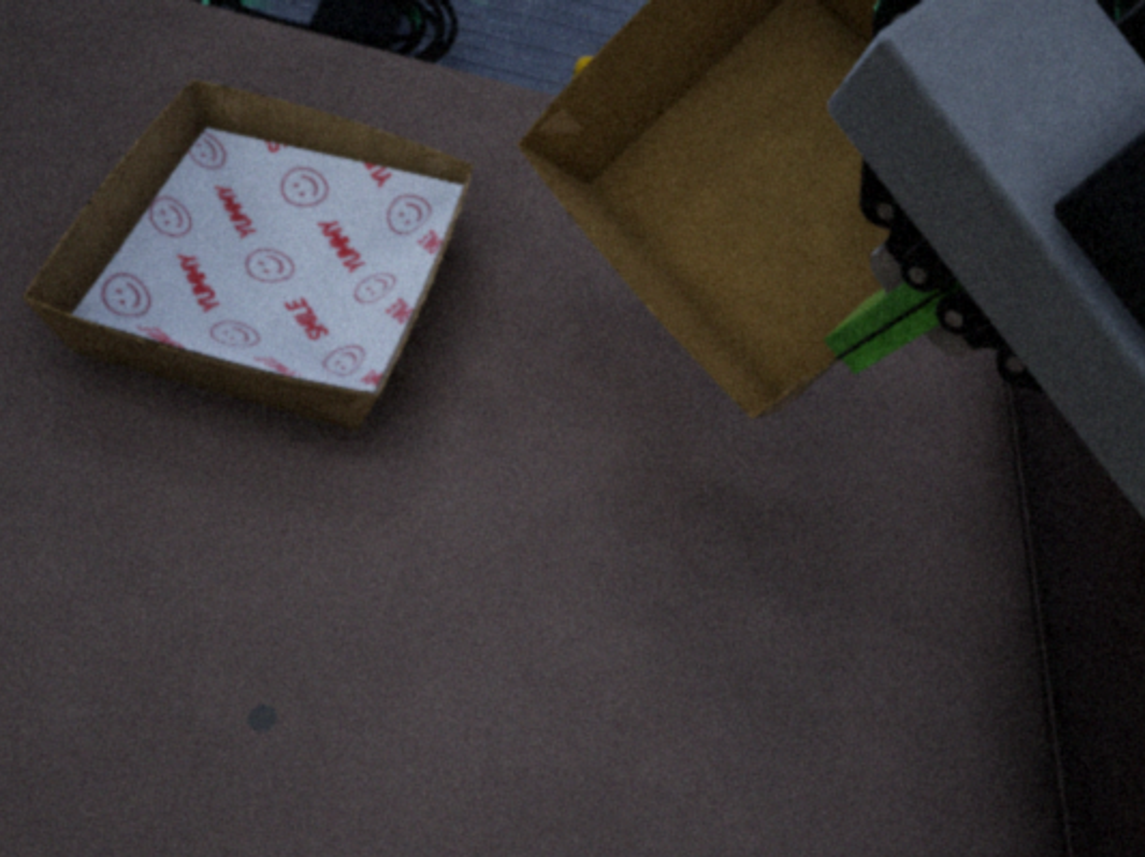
What is the depth value of the white printed paper located at (284, 278)?
Answer: Roughly 17.0 inches.
Can you estimate how wide the white printed paper located at (284, 278) actually is?
Answer: roughly 4.5 inches
